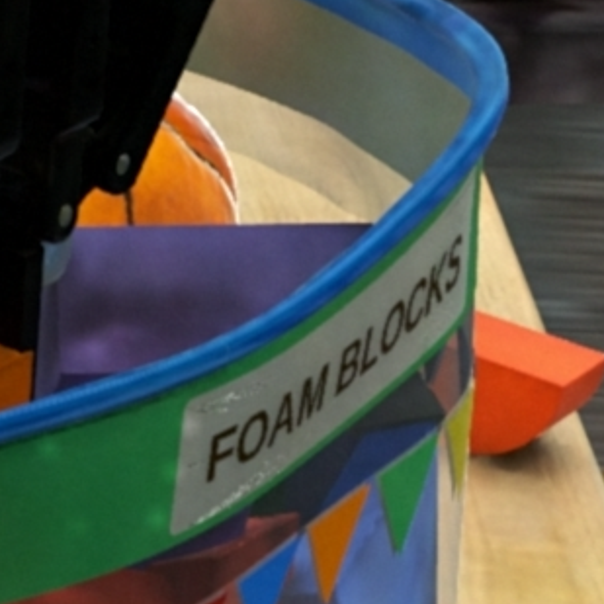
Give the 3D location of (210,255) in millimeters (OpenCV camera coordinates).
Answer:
(-20, -10, 791)

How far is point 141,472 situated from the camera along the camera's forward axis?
65.3 cm

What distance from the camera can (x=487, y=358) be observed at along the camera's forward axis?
124.8 centimetres

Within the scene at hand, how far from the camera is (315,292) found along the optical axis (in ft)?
2.209

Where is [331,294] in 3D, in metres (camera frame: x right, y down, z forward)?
(0.006, -0.001, 0.677)

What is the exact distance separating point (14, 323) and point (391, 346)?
0.075 m

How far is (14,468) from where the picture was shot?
24.94 inches

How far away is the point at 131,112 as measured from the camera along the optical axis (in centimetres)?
71.3

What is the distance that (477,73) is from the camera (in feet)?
2.461

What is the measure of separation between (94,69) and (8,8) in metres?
0.034

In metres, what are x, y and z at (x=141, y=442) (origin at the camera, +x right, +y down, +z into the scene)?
(-0.029, 0.026, 0.650)

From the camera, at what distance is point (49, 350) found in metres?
0.785

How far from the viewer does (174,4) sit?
2.337 ft

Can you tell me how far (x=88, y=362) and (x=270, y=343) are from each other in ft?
0.375

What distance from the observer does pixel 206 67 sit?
0.863 m

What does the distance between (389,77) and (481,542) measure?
41.6 centimetres

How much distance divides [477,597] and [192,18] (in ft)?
1.577
